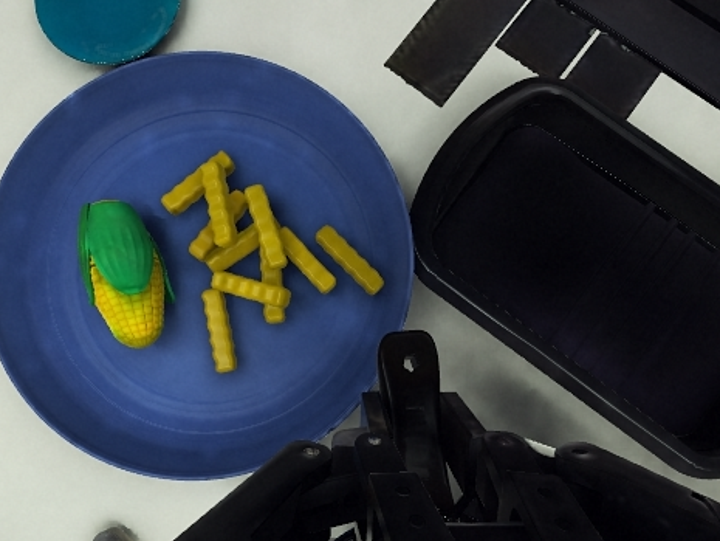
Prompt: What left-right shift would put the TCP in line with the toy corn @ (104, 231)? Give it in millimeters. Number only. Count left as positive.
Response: 155

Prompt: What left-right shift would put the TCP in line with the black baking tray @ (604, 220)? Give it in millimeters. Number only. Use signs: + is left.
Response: -147

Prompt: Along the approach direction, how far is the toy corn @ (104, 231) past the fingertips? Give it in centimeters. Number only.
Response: 8.3

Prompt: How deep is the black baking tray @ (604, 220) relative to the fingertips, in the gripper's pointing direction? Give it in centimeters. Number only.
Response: 13.1

